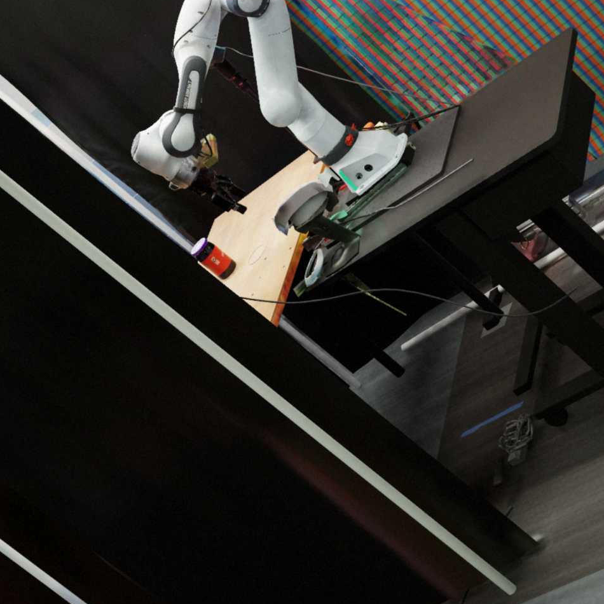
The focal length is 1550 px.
Question: How far back from the lens is the curved shell at (290,213)?
Answer: 4.15 meters

Question: Distance from pixel (338,523) to the curved shell at (290,213)?
Answer: 0.85 meters

Question: Does pixel (339,534) fall at a range of less than 3 meters from the camera? Reply YES or NO.
Answer: NO

Question: Need depth of pixel (65,260) from the camera.
Answer: 3.78 meters

Question: Say the depth of pixel (266,246).
Answer: 4.68 meters

